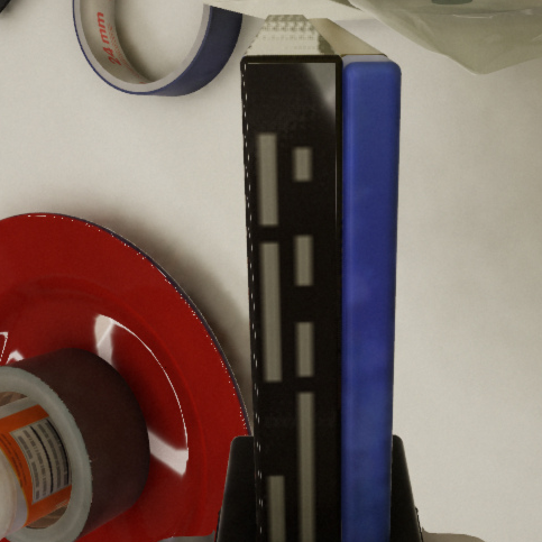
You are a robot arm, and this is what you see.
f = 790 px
distance camera to the duct tape roll near (94, 441): 410 mm
farther from viewpoint the dvd case near (325, 166) vs the blue tape roll near (189, 76): the blue tape roll
d_depth(point (507, 175), point (369, 297)): 214 mm
